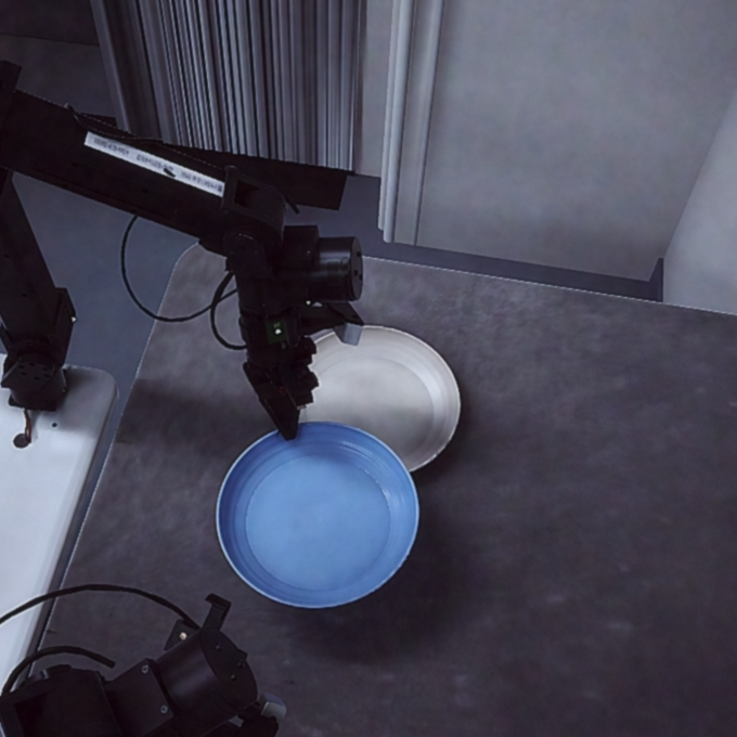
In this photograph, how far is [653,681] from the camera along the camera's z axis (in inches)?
42.17

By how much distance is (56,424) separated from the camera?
3.936ft

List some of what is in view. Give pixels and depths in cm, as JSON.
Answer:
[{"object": "blue plate", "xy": [317, 531], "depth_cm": 107.0}]

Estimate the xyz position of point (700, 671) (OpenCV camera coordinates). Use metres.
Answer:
(0.330, 0.301, 1.078)

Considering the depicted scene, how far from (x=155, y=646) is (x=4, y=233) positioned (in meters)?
0.427

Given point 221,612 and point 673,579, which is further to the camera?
point 673,579

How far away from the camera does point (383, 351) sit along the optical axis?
1.264 m

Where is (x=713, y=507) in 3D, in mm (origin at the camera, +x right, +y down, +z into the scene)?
(374, 151, 1177)

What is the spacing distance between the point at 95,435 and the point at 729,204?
110.4cm

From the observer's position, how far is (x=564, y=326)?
1.302m

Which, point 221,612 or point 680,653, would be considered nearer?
point 221,612

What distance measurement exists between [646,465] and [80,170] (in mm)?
687

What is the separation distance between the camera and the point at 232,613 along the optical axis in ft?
3.582

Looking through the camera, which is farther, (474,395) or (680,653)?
(474,395)

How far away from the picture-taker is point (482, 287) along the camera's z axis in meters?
1.329

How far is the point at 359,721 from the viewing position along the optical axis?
103.9 centimetres

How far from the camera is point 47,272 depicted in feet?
3.525

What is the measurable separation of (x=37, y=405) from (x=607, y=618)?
655 mm
